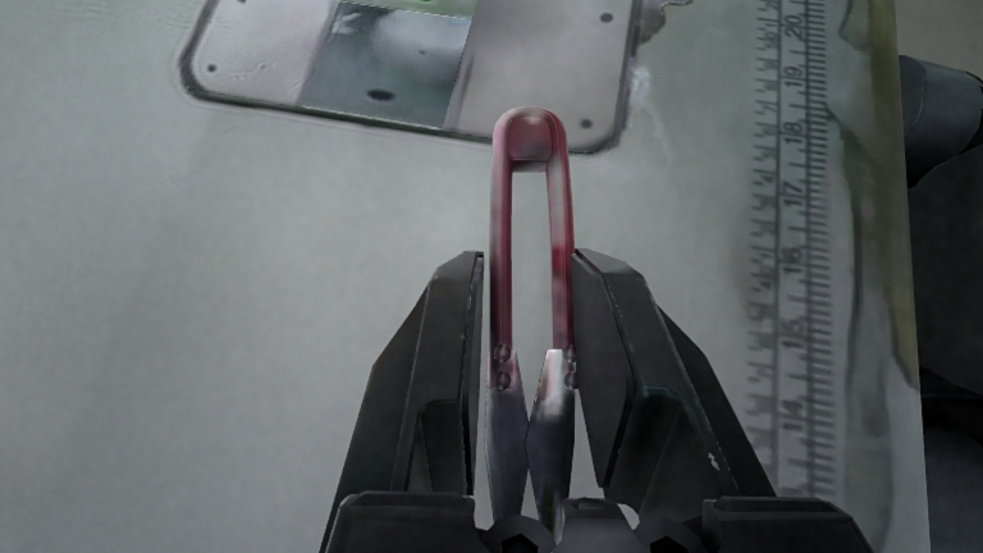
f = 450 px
Query: Which direction and how far sideways to align the fingertips with the sewing machine slide plate located at (356, 58)?
[A] right 7 cm
[B] left 7 cm
Result: B
Query: Along the approach direction, how far must the gripper still advance to reach the sewing machine slide plate located at (356, 58)?
[A] 15 cm
[B] 11 cm
Result: B
